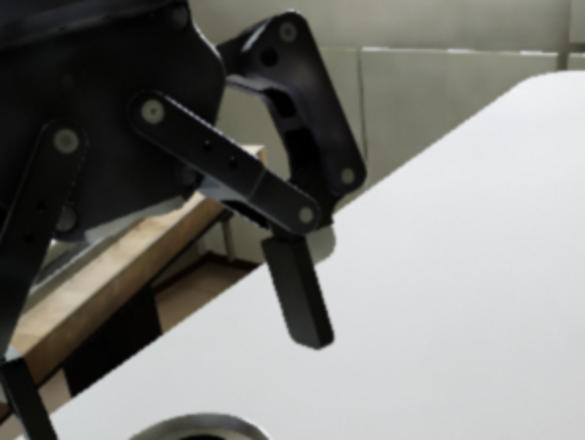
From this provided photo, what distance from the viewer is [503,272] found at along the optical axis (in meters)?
0.579

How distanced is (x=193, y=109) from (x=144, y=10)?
3.0 cm

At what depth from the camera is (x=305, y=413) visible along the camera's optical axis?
0.444 metres

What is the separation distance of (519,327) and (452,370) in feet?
0.218

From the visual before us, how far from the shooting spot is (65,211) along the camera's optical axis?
0.213 metres

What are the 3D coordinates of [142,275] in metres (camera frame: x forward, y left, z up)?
(0.683, 0.132, -0.050)

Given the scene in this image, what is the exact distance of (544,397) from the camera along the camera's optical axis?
435 millimetres

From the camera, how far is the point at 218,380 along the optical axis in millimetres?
485

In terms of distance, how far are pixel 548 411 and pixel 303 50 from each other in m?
0.276

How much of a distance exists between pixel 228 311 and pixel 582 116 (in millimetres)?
534

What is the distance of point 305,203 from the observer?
24.3 centimetres

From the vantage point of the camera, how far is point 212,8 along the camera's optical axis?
196.9 cm

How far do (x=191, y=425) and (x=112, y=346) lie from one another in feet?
1.476

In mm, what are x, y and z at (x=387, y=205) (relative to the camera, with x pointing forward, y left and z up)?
(723, -87, 12)

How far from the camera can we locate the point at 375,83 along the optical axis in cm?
175.2

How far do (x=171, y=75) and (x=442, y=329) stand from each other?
33.8 centimetres

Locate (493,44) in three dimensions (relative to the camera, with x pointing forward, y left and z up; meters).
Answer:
(1.573, -0.394, 0.340)

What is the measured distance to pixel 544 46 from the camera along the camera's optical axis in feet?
4.971
